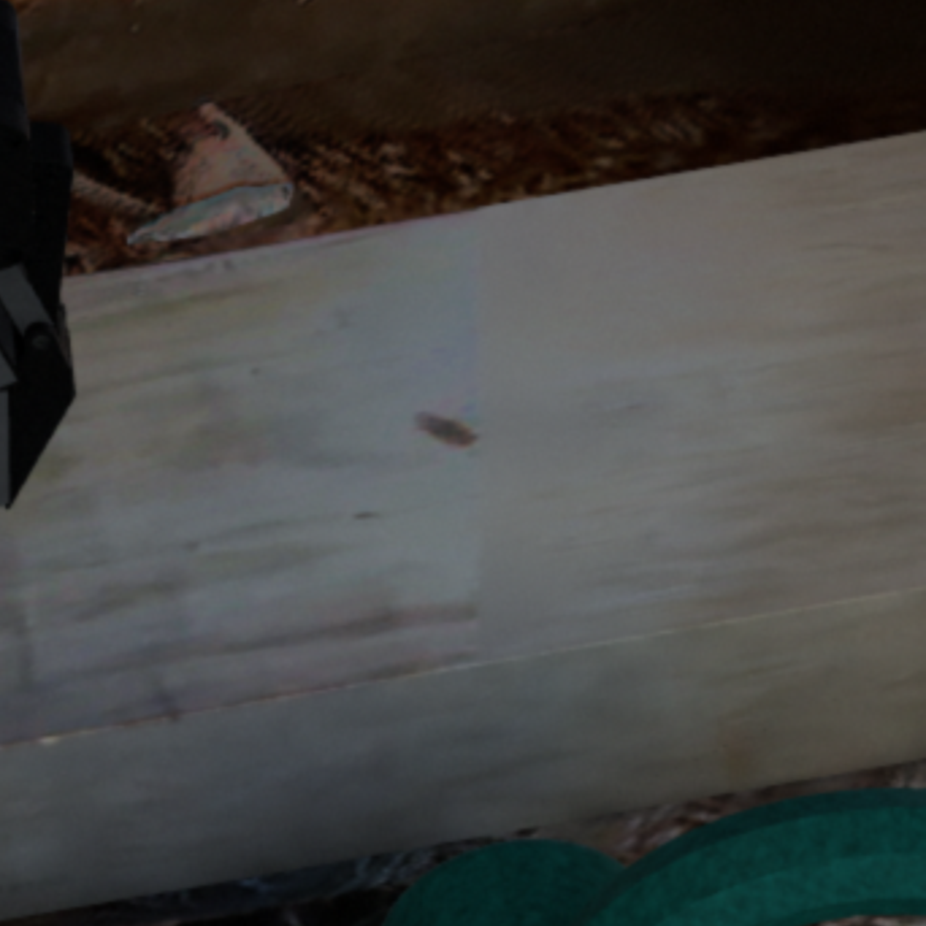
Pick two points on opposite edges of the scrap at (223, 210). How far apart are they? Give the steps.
True span ≈ 8.3 cm
Edges: (130, 243), (292, 187)
Span in pixels = sqrt((292 - 130)^2 + (243 - 187)^2) = 171 px
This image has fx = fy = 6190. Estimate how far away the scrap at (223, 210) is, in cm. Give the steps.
Distance from the camera = focal length * true span / span in pixels = 6190 * 8.3 / 171 = 300.5 cm
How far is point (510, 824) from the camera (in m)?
1.625
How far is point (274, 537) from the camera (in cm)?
161.5
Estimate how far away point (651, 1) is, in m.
2.854
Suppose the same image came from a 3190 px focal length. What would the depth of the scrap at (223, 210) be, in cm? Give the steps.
Distance from the camera = focal length * true span / span in pixels = 3190 * 8.3 / 171 = 154.8 cm
